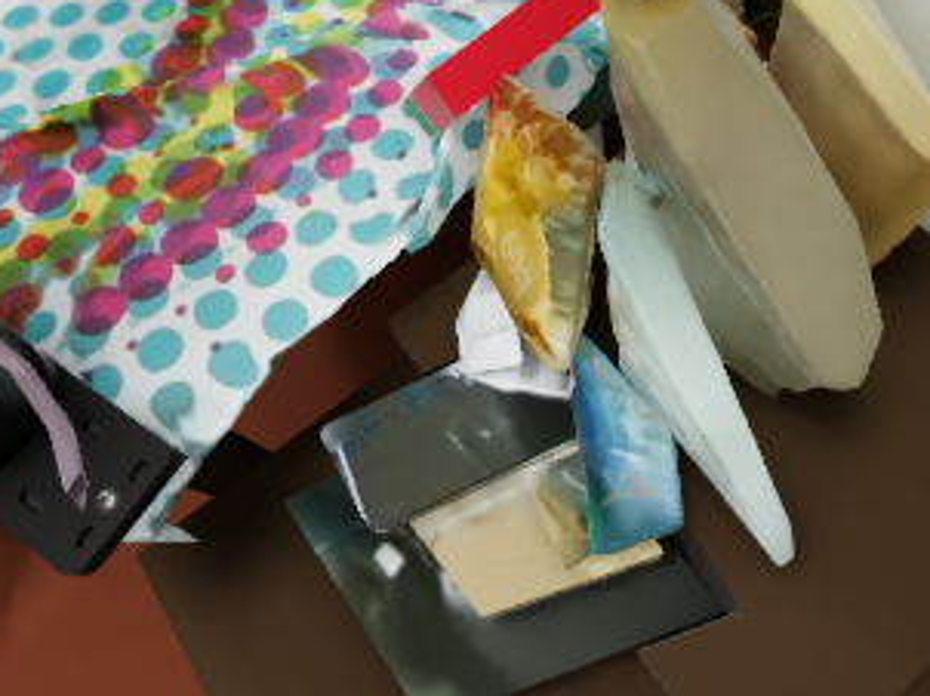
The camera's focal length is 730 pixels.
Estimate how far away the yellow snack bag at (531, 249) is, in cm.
36.7
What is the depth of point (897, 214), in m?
0.341
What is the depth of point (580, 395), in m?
0.403
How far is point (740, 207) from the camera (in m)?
0.285
